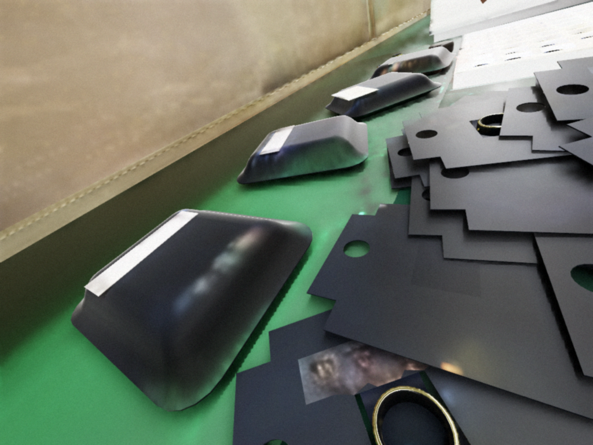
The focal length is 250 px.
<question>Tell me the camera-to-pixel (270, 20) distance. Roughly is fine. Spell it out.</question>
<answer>Sixty-one centimetres.</answer>
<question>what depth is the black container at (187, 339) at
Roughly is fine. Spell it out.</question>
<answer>Eleven centimetres.</answer>
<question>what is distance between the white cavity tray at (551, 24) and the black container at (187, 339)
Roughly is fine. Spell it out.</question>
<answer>Sixty-four centimetres.</answer>
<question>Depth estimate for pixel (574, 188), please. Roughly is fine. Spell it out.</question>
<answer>Twelve centimetres.</answer>
